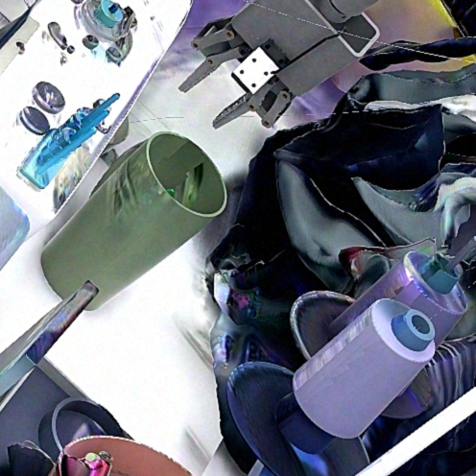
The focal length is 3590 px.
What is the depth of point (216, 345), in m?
3.339
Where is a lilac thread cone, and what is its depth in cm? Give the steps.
Location: (354, 375)
Endpoints: (325, 346), (385, 406)
Apparent span = √((385 - 325)² + (406 - 346)²) = 85 px
Physical span ≈ 6.5 cm
Depth = focal length × physical span / apparent span = 3590 × 6.5 / 85 = 274.5 cm
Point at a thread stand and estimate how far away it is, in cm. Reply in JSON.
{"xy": [251, 413], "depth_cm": 277.3}
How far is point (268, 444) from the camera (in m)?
2.759
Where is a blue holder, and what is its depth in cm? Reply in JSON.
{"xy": [44, 172], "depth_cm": 289.6}
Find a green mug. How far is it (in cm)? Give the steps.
Location: (129, 214)
Endpoints: (48, 282), (207, 155)
Apparent span = √((207 - 48)² + (282 - 155)²) = 203 px
Physical span ≈ 18.3 cm
Depth = focal length × physical span / apparent span = 3590 × 18.3 / 203 = 323.6 cm
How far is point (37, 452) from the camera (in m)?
2.887
